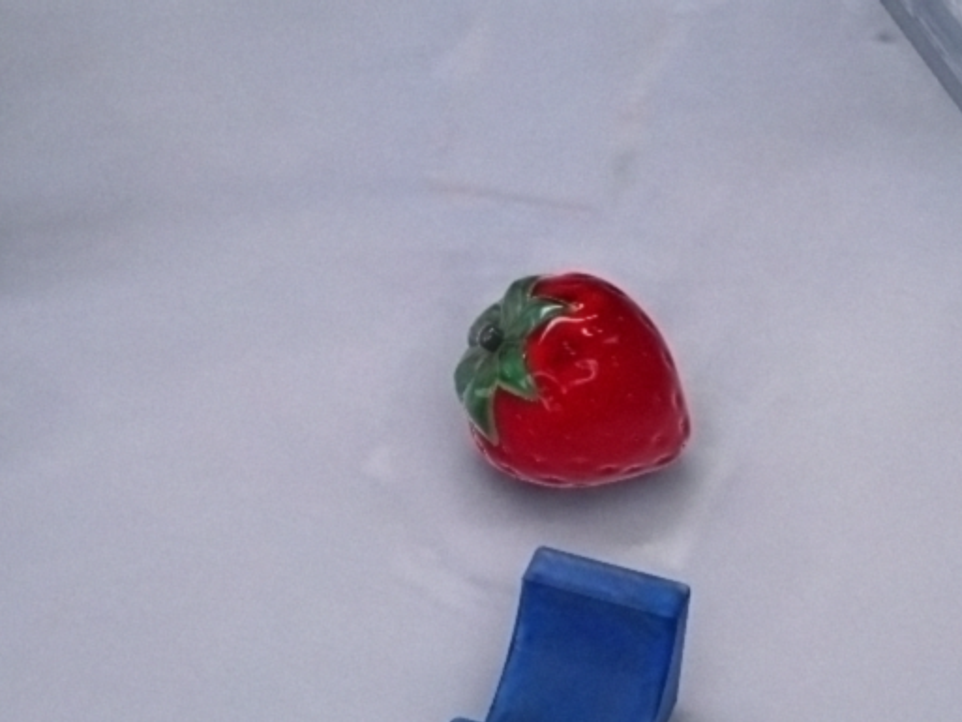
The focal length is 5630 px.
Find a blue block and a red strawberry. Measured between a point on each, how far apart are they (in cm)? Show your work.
Blue block: pixel (565, 670), depth ≈ 102.4 cm
Red strawberry: pixel (571, 385), depth ≈ 105.9 cm
Difference in the image plane ≈ 5.2 cm
Depth difference = 105.9 - 102.4 = 3.5 cm
Straight-line distance = sqrt(difference in the image plane^2 + depth difference^2) = sqrt(5.2^2 + 3.5^2) = 6.3 cm
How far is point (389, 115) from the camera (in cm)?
117.3
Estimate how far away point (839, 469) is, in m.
1.098
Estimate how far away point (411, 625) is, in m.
1.052
